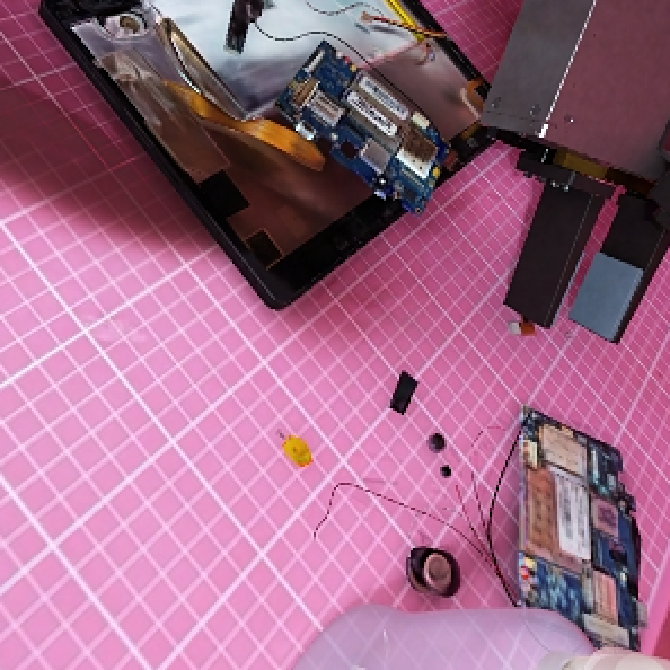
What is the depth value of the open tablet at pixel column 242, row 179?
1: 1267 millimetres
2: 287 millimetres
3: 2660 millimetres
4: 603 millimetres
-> 2
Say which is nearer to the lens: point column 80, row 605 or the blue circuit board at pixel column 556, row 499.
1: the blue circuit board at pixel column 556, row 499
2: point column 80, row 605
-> 2
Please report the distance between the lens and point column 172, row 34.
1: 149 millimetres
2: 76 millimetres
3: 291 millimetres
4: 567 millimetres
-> 3
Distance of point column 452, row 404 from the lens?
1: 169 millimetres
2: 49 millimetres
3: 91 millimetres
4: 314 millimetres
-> 4
